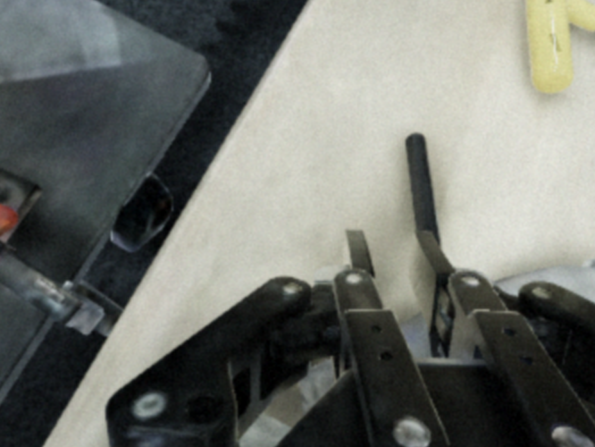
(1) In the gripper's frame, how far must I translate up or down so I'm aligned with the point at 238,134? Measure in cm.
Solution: up: 4 cm
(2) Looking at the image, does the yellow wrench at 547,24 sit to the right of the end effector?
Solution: yep
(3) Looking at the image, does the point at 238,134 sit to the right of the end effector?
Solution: nope
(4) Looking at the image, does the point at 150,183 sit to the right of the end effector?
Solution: nope
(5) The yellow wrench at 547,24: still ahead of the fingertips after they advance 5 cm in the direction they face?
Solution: yep
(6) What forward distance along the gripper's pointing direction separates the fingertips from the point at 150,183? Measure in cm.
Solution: around 13 cm
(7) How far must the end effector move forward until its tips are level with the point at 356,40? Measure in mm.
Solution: around 92 mm
